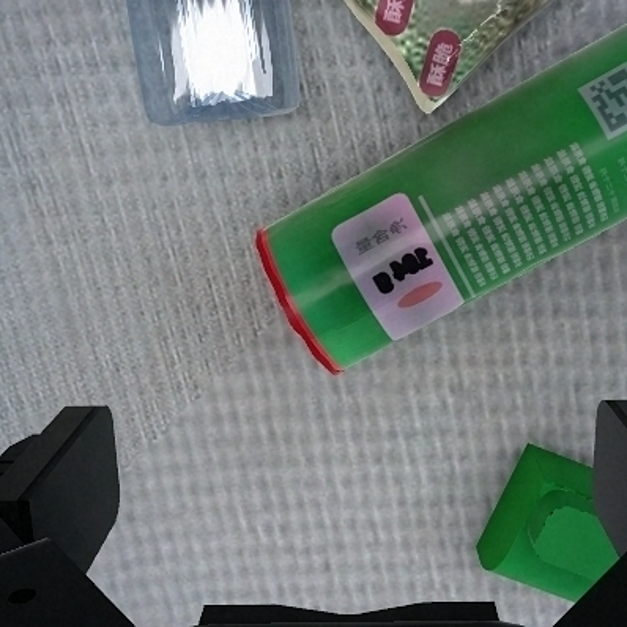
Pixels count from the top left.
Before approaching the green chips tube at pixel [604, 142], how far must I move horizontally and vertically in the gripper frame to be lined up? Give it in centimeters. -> Move the gripper 8.5 cm to the right and 4.3 cm up.
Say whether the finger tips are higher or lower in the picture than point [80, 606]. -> The finger tips are higher in the picture.
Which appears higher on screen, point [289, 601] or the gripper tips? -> In the shot, the gripper tips appear higher than point [289, 601].
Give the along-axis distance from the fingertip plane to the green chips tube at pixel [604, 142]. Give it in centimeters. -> 15.1 cm from the fingertips.
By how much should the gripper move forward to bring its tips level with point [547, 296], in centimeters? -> Still 21.5 cm.
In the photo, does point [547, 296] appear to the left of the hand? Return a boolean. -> False
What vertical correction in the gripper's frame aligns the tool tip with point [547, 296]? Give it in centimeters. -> In the tool frame, the vertical correction needed to align with point [547, 296] is 2.8 cm down.
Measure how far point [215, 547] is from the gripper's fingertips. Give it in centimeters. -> About 27.0 cm.
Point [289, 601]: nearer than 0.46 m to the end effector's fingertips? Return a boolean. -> True
